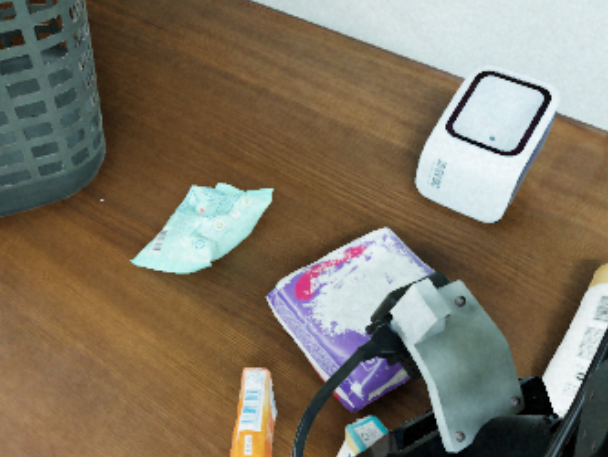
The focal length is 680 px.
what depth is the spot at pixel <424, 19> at approx. 0.788 m
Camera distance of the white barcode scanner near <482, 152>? approx. 0.620 m
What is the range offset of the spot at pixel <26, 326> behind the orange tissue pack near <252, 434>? approx. 0.122 m
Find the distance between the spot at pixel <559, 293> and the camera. approx. 0.587 m
